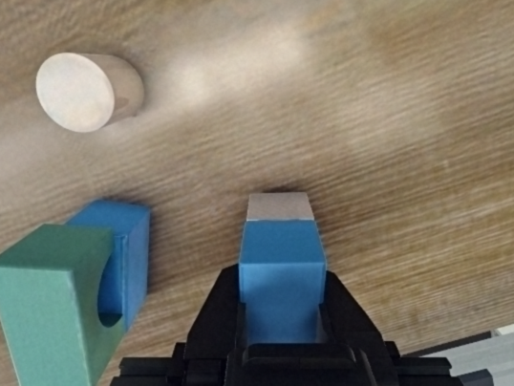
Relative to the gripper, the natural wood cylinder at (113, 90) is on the left.
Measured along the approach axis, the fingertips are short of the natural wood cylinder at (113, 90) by 0.009 m.
